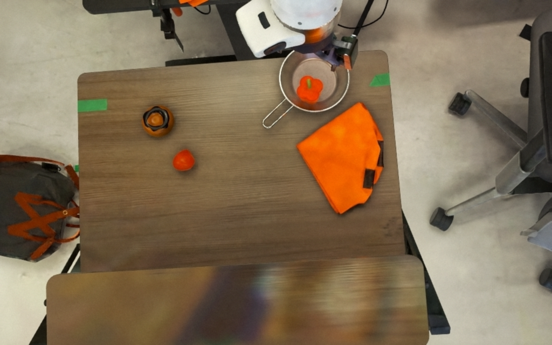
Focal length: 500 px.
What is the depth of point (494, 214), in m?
1.607
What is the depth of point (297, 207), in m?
0.962
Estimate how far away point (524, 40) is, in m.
1.668
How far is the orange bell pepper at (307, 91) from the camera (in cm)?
100.0
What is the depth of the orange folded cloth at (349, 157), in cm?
96.3
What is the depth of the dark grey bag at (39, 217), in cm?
164.7
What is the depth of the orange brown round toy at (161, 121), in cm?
93.9
